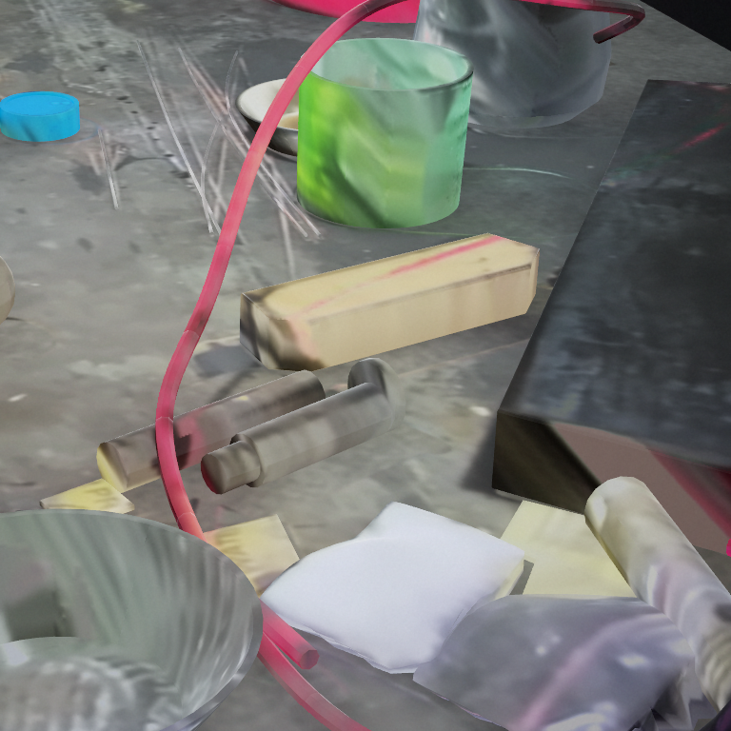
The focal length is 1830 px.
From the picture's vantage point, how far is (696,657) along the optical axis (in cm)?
39.7

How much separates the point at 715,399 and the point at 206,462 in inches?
5.26

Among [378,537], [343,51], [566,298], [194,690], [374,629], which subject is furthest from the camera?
[343,51]

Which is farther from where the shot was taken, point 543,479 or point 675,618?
point 543,479

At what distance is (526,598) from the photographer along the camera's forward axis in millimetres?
427

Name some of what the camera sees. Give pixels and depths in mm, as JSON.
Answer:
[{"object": "blue plastic cap", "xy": [21, 124], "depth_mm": 700}, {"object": "light wooden block", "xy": [302, 341], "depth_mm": 532}, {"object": "long beige-grey cylinder", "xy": [701, 621], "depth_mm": 401}, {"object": "grey metal rod", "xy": [372, 391], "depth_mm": 496}, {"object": "red hose", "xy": [176, 485], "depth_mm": 454}]

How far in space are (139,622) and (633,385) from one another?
0.504 feet

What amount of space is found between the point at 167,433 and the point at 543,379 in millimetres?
100

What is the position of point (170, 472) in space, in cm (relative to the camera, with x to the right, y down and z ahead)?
(-4.9, 2.7, 45.7)

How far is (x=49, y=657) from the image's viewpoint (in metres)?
0.400

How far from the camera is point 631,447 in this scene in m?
0.455

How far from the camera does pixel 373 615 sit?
0.415 m

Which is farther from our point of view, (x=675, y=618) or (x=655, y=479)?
(x=655, y=479)

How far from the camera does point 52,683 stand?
0.391m

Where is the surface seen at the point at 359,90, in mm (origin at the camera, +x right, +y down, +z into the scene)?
(-2, -92, 614)

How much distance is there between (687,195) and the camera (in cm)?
60.9

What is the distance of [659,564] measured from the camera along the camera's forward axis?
0.421 m
